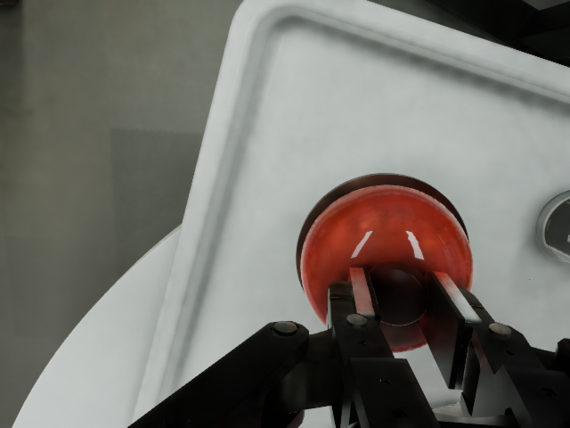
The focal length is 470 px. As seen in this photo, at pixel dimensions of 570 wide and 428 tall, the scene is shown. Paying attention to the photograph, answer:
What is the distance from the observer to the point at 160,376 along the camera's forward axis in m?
0.281

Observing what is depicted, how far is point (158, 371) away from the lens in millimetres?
279

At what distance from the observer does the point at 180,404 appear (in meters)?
0.090

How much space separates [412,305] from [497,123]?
0.152 m

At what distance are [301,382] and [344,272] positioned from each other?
6.0 cm

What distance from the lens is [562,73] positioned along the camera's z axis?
23.0cm

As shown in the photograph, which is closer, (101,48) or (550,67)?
(550,67)

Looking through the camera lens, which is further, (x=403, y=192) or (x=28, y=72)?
(x=28, y=72)

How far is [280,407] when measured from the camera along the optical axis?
0.376 ft

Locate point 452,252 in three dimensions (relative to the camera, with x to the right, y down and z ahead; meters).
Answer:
(0.059, 0.014, 0.165)

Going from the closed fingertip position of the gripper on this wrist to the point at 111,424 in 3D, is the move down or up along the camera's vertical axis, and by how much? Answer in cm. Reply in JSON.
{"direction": "down", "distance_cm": 11.8}

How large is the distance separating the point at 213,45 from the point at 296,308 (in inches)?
30.80

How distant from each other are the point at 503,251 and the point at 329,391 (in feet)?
0.668

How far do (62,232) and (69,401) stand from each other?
0.827 metres

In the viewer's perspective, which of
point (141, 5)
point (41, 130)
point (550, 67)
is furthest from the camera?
point (41, 130)

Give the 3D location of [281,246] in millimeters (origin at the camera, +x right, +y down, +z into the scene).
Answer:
(-2, 20, 285)

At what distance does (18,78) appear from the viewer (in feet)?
3.226

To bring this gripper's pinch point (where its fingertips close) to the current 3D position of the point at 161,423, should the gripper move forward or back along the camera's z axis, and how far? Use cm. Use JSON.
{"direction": "back", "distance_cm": 8.1}

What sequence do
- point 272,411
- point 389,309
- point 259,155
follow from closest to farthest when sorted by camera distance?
1. point 272,411
2. point 389,309
3. point 259,155

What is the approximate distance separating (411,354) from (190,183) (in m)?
0.797

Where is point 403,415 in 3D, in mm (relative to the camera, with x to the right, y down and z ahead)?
(21, 35, 82)

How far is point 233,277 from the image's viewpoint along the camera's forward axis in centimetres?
29.2

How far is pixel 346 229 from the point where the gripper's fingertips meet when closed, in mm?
29

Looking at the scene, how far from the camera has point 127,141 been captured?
100.9 centimetres

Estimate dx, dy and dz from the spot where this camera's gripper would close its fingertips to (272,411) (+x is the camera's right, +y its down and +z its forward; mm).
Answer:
(-41, 20, -49)

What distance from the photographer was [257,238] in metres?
0.285
